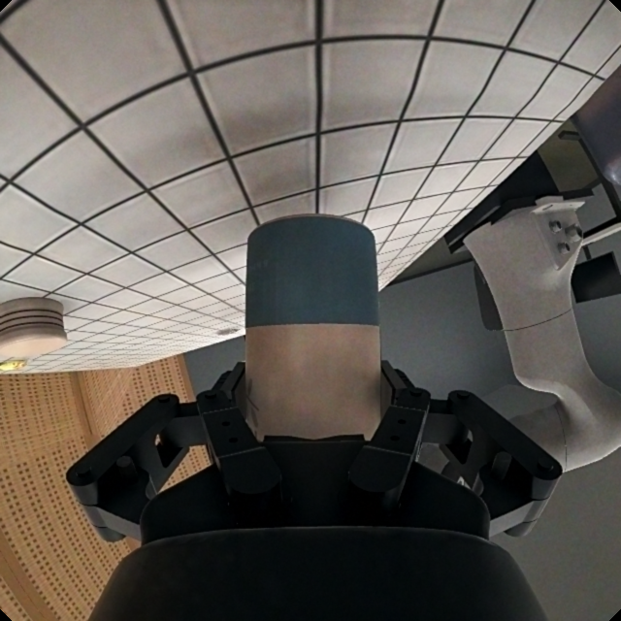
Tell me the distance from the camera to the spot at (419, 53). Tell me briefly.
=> I'd say 7.1 centimetres.
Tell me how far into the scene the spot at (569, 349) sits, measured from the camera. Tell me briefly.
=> The camera is 27.2 centimetres from the spot at (569, 349).
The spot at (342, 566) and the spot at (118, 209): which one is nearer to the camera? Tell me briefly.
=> I'd say the spot at (342, 566).
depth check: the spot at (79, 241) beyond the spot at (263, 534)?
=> yes
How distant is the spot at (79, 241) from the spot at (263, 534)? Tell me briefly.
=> About 15.7 centimetres apart.
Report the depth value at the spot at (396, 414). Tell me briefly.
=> It's roughly 8.4 centimetres from the lens.
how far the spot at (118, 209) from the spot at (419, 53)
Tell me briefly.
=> Around 13.8 centimetres.
